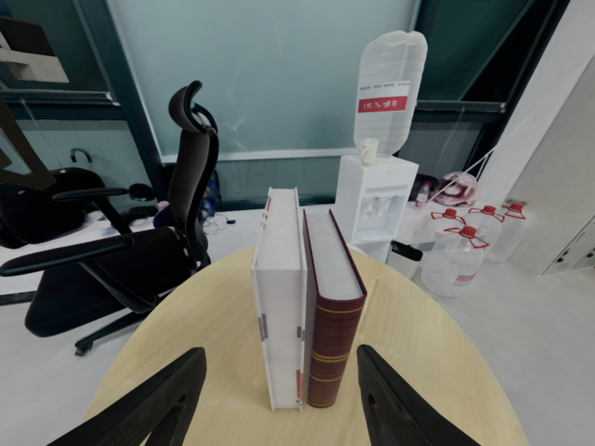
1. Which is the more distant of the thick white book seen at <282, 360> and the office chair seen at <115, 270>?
the office chair
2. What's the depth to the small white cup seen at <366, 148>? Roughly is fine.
about 0.86 metres
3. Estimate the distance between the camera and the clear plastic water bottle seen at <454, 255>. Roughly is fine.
about 1.11 metres
